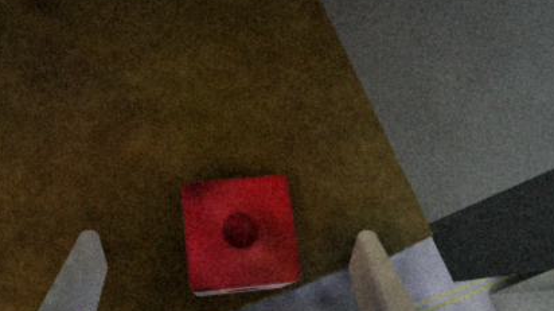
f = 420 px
Set the gripper width for the red block seen at <260, 226>: how wide is it in centimeters? Tell me briefly. -> Around 3.4cm across.
the depth at the red block seen at <260, 226> in centimeters? Tell me briefly. -> 12.9cm, roughly.
